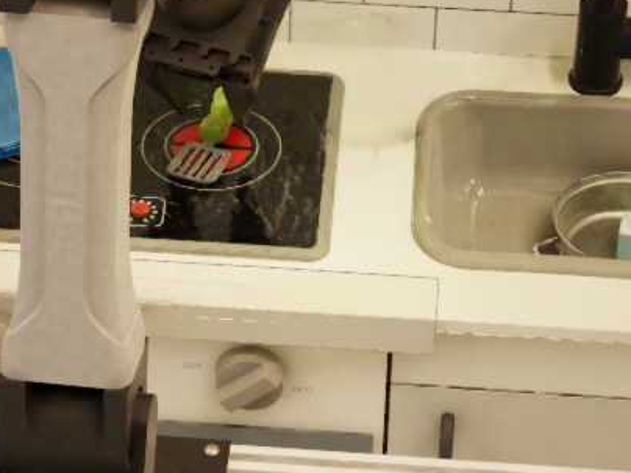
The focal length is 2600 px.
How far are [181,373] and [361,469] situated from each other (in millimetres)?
183

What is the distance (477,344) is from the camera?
1.595 metres

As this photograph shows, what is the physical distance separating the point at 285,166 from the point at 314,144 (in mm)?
30

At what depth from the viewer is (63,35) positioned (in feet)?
3.943

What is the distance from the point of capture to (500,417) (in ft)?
5.358

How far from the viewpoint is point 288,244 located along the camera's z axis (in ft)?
5.306

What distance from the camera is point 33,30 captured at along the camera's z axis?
1203mm

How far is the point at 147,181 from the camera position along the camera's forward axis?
1.662m

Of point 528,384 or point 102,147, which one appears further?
point 528,384

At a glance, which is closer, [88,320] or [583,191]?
[88,320]

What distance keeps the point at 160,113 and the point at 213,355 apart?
0.622ft

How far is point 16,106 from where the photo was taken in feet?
5.604

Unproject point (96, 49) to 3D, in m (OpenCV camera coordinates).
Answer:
(-0.102, -0.087, 1.203)

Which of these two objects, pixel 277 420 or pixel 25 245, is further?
pixel 277 420

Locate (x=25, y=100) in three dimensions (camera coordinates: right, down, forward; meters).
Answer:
(-0.136, -0.064, 1.221)

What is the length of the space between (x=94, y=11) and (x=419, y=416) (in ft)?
1.683

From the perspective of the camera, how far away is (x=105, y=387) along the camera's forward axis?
127.7cm

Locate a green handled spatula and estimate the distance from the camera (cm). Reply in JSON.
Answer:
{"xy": [208, 128], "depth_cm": 168.4}
